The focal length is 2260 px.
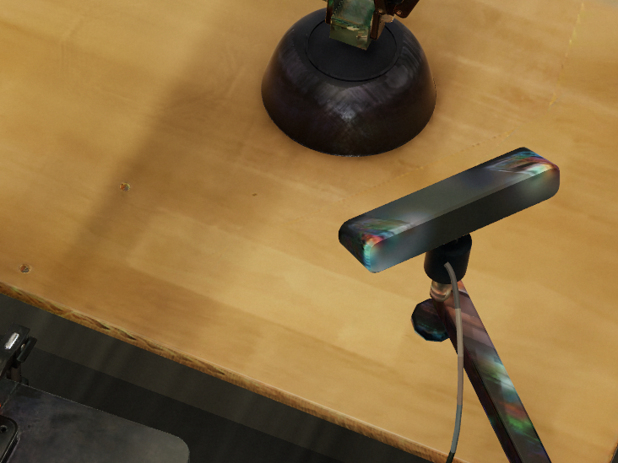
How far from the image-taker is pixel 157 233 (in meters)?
2.088

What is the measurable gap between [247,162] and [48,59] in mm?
233

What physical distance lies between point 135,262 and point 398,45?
334 millimetres

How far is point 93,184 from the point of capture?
212.0cm

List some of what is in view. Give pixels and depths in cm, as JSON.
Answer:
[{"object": "green block", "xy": [349, 17], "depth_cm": 211.2}, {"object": "black bowl", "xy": [321, 79], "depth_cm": 213.2}]

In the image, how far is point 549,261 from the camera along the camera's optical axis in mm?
2093

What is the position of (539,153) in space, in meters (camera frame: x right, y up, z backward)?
(0.222, 0.076, -2.174)

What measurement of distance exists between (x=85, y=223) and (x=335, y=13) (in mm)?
305

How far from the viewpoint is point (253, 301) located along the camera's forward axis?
2.045 metres

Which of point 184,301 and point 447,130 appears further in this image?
point 447,130

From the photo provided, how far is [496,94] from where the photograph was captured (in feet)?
7.278

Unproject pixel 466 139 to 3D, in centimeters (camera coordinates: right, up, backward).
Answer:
(15.2, 8.9, -218.0)

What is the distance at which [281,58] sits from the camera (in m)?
2.161

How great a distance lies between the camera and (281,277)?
206.4cm

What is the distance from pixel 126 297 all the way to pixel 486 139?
0.394 meters

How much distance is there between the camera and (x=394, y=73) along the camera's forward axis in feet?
7.022

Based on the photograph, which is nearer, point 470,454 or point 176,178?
point 470,454
